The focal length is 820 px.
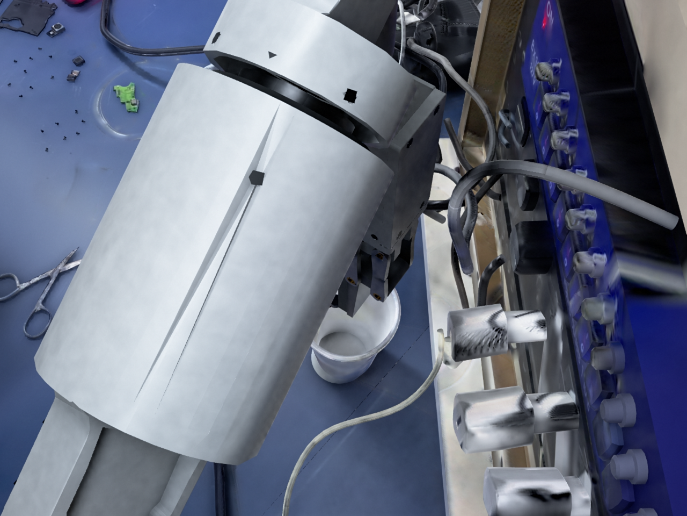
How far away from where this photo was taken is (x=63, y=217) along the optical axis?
28.51 inches

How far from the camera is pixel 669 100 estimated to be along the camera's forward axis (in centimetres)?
35.5

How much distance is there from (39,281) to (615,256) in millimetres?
489

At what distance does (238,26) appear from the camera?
22.1 centimetres

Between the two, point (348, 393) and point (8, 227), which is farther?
point (8, 227)

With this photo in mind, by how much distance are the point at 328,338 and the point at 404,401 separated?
0.164 metres

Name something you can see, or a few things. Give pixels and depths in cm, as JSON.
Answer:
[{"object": "metal scissors", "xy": [52, 274], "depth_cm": 69.0}, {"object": "dark gray cover plate", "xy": [38, 19], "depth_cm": 83.7}, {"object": "black cable", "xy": [106, 6], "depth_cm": 83.9}]

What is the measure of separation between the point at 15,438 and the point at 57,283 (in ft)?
0.441

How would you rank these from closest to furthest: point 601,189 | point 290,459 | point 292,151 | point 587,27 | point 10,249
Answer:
point 292,151
point 601,189
point 587,27
point 290,459
point 10,249

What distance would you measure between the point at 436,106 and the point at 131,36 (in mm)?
551

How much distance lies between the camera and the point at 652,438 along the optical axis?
0.360 m

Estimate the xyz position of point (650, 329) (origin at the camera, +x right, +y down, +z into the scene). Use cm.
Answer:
(14.3, 3.3, 38.1)

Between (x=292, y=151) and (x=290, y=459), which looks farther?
(x=290, y=459)

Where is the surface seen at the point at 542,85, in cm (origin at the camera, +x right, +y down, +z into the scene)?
(12.5, -10.8, 50.9)

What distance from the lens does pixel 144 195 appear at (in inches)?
8.49

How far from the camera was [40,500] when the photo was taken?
223mm

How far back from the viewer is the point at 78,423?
0.222m

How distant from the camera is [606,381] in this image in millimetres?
410
